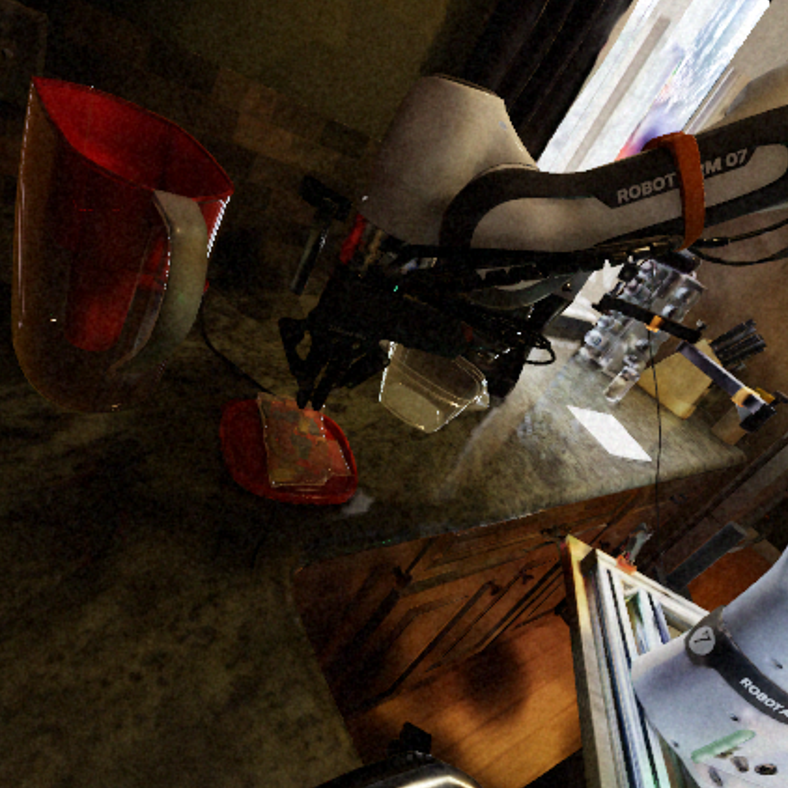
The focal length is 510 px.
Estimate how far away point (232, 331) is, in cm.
74.0
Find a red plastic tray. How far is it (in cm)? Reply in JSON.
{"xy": [238, 417], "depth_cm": 58.8}
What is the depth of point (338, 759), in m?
0.355
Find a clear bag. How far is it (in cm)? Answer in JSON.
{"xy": [288, 426], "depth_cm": 57.7}
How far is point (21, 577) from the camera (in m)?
0.353
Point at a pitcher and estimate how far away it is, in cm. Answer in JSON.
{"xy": [116, 260], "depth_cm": 40.1}
